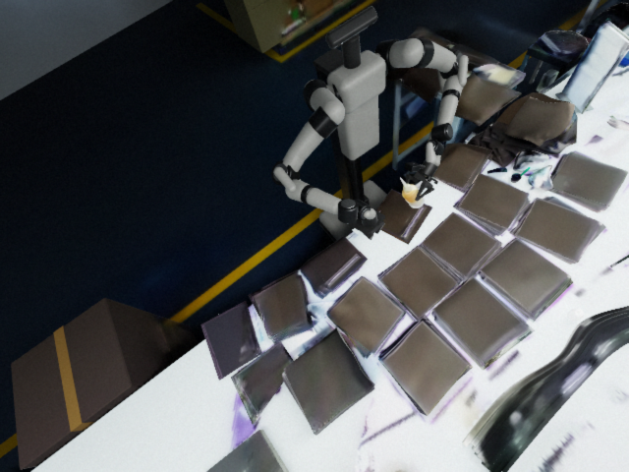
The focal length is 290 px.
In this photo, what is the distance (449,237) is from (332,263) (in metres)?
0.484

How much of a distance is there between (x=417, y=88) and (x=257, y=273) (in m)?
1.534

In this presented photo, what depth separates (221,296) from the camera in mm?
2123

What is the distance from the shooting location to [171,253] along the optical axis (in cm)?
239.7

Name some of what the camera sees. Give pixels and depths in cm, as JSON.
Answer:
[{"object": "brown sheet", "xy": [541, 129], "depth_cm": 120.1}]

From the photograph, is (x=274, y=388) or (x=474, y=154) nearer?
(x=274, y=388)

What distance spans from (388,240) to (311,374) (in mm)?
609

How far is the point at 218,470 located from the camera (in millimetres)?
953

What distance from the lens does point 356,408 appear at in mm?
988

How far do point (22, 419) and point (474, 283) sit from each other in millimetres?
1921

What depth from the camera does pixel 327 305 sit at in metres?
1.164

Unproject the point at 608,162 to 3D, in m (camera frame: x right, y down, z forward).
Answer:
(1.203, -0.299, 1.200)

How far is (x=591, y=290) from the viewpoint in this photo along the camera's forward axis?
100.4 cm

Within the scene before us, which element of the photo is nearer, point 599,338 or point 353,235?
point 599,338

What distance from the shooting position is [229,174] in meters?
2.673

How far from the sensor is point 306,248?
2161 mm

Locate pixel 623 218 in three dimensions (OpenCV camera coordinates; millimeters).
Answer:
(1146, -64, 1089)

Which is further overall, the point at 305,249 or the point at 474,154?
the point at 305,249
